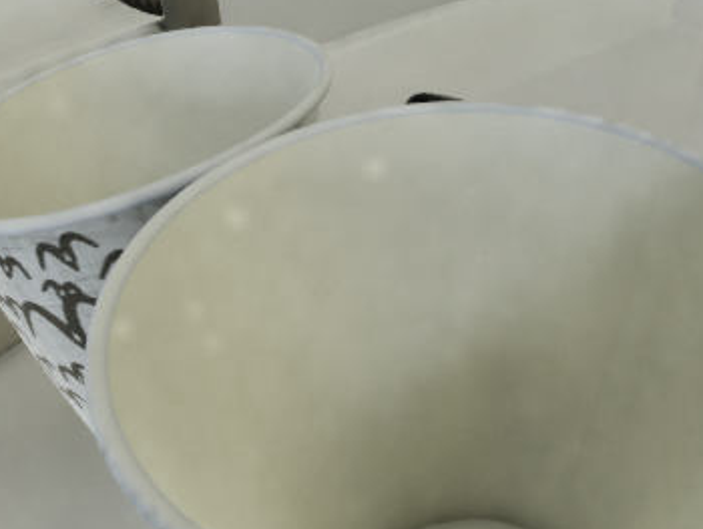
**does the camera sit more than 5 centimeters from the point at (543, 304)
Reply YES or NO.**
YES

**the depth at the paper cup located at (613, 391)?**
11.8 centimeters

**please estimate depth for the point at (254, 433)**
11.2 centimeters

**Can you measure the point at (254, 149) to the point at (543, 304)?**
5.9 centimeters

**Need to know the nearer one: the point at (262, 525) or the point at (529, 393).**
the point at (262, 525)

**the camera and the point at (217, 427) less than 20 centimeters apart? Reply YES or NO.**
YES

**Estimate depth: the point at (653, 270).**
10.2 centimeters

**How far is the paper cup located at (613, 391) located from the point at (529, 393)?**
2.0 centimeters

